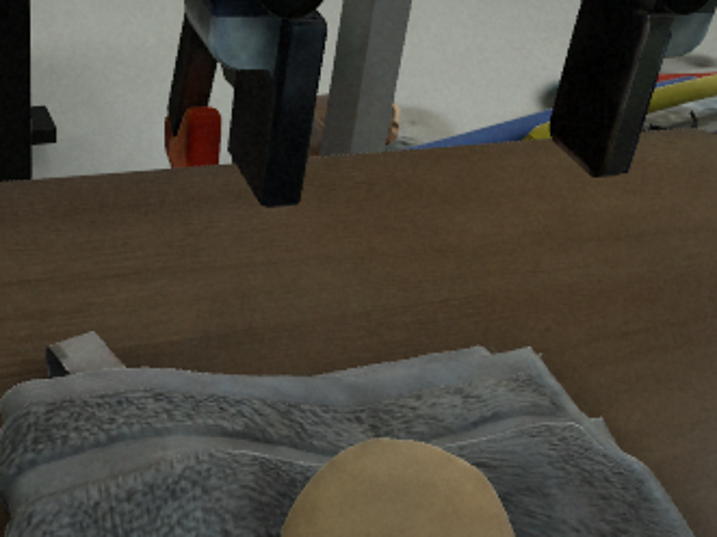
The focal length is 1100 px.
The depth of the spot at x=336, y=243 is 42.6 centimeters.
The depth of the spot at x=263, y=74 is 19.2 centimeters.
The depth of the spot at x=152, y=208 is 42.6 centimeters.
The depth of the spot at x=63, y=204 is 42.0 centimeters.
The depth of the spot at x=241, y=128 is 20.6 centimeters.
The depth of the spot at x=371, y=323 is 38.7 centimeters.
